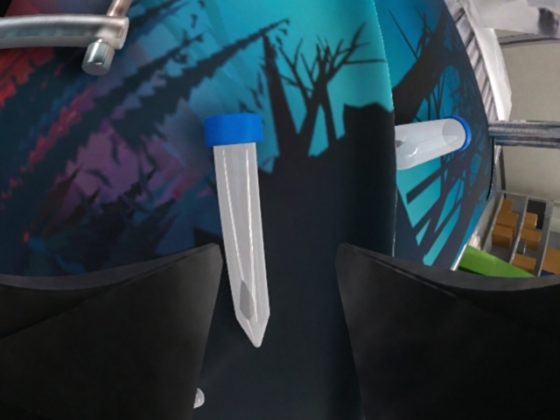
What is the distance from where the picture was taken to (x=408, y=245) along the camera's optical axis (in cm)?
19.3

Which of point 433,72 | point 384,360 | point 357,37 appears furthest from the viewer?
point 433,72

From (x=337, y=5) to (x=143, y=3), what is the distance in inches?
4.31

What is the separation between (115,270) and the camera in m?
0.04

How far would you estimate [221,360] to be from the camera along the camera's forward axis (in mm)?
119

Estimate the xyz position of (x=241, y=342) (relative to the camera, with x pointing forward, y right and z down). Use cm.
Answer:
(12.5, -2.1, 7.1)

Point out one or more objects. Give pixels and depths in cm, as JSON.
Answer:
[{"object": "large clear plastic tube", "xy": [419, 138], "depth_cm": 13.4}]

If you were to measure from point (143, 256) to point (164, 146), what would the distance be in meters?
0.05

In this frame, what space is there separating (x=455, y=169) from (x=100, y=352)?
29.6cm

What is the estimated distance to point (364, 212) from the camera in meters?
0.14

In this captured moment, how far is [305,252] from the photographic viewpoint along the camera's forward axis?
137mm

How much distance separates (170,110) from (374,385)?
0.382ft

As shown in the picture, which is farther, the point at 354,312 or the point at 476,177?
the point at 476,177

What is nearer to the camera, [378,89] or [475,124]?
[378,89]

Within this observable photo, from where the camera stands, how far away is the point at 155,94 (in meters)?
0.09

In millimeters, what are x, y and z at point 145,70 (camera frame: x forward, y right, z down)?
(82, -53, -55)

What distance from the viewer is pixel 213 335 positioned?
11.7 cm

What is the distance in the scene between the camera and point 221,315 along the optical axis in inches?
4.64
